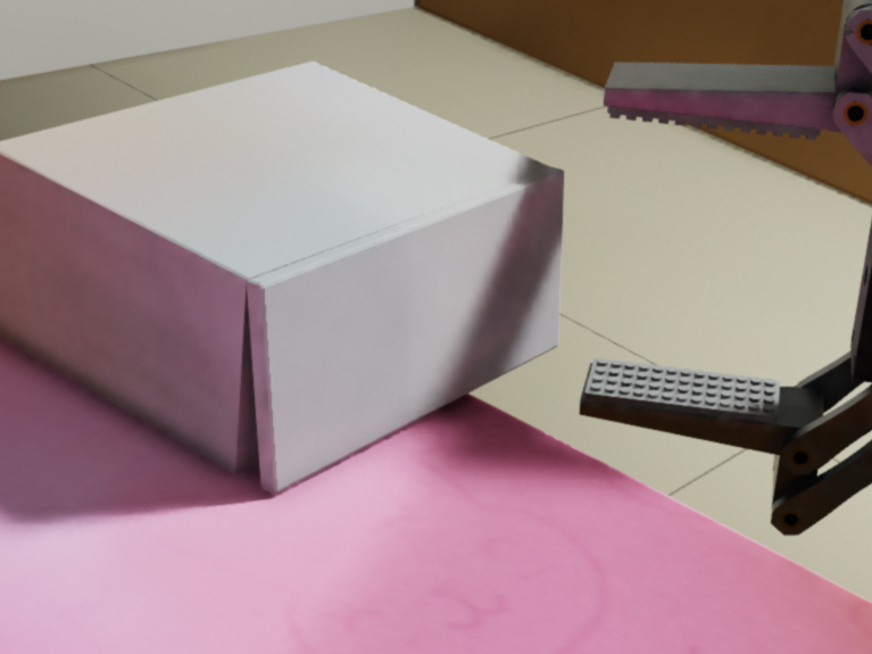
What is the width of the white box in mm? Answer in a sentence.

I'd put it at 139 mm.

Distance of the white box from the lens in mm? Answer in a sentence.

It's 332 mm away.

